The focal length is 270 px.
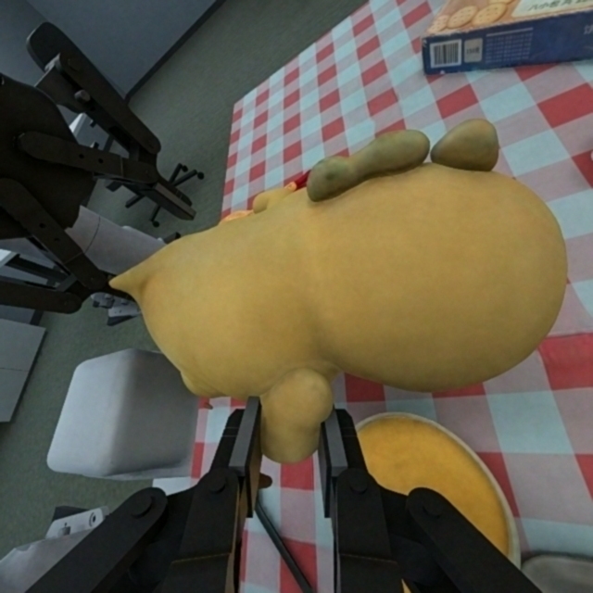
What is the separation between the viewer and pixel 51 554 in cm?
32.6

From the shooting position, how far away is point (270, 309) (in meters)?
0.104

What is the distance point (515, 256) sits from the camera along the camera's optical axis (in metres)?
0.074

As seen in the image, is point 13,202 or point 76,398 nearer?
point 13,202

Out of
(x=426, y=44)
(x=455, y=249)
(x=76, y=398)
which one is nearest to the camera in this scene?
(x=455, y=249)

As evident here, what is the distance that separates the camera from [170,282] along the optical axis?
126 millimetres

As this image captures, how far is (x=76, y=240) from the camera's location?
0.424 metres

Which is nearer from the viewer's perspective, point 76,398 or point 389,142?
point 389,142

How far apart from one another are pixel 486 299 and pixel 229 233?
0.327 feet

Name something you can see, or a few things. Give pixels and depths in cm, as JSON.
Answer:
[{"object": "beige bowl", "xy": [512, 536], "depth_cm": 14.8}, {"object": "yellow plush toy", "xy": [433, 245], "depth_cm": 7.9}, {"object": "dark spoon", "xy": [298, 577], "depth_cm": 23.9}]

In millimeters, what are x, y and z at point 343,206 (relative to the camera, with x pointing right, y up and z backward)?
(18, 35, -105)

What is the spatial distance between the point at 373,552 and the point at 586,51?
1.497ft

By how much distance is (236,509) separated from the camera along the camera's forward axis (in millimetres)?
71

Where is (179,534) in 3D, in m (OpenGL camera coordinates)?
(-0.030, -0.061, -0.069)

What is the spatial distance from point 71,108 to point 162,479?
3.286 feet

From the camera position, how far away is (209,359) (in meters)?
0.110

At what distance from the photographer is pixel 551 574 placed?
0.528 feet

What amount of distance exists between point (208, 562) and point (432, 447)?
0.595 feet
